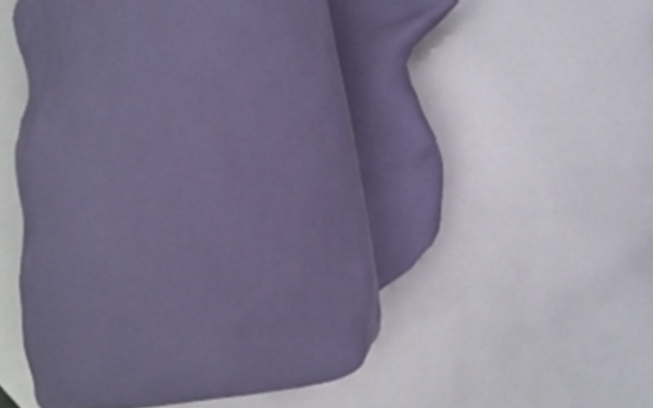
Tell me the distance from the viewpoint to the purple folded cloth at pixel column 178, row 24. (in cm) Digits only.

17.9

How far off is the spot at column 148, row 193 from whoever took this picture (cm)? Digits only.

18.1

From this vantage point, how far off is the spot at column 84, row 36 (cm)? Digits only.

18.1

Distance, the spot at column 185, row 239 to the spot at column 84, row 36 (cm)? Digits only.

4.3

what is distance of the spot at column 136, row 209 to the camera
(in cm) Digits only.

18.1

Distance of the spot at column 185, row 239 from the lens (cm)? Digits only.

18.2

